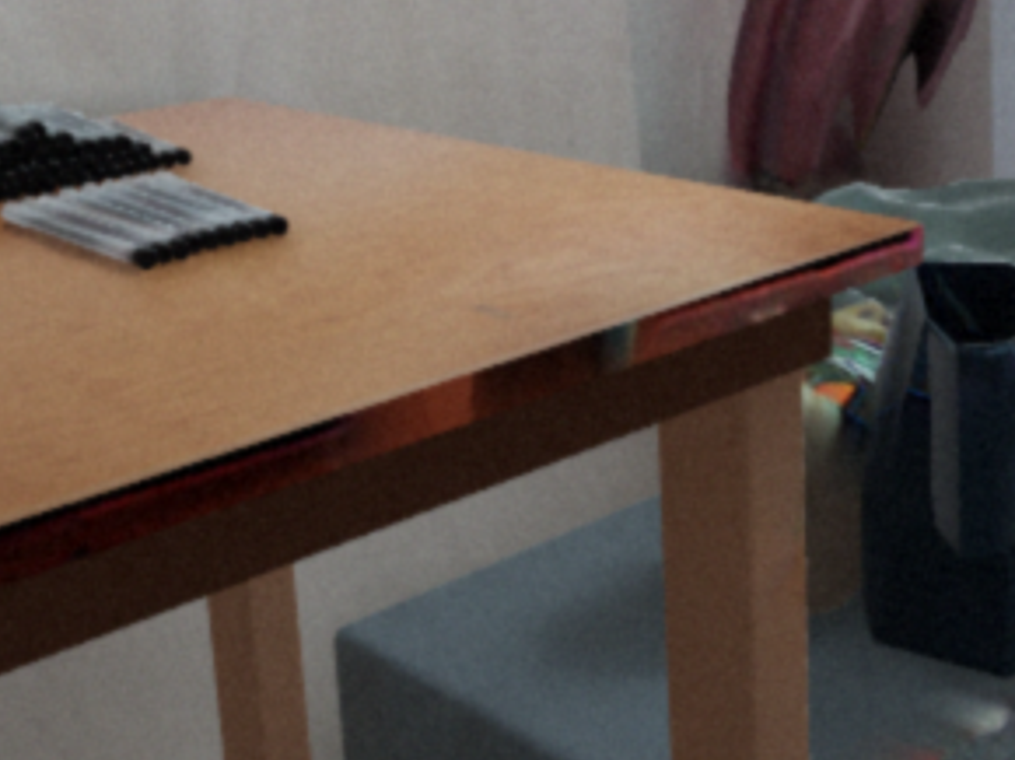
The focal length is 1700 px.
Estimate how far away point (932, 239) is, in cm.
155.3
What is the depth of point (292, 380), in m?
0.598
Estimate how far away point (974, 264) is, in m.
1.247
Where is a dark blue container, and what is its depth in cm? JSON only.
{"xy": [978, 443], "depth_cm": 108.3}
